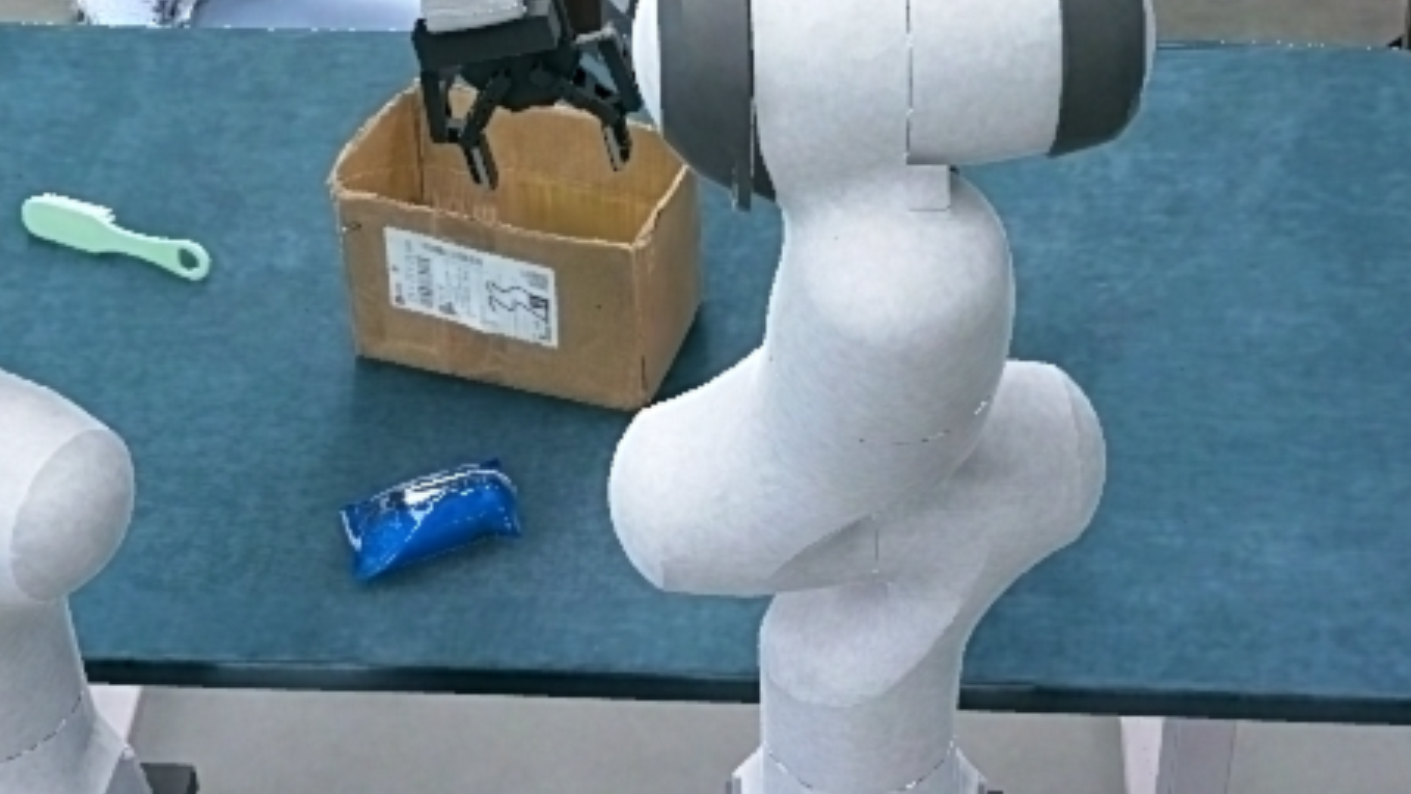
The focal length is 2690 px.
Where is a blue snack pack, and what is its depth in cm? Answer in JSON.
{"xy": [390, 521], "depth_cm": 180.4}
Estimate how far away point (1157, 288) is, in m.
2.038
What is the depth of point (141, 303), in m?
2.027
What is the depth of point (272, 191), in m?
2.131
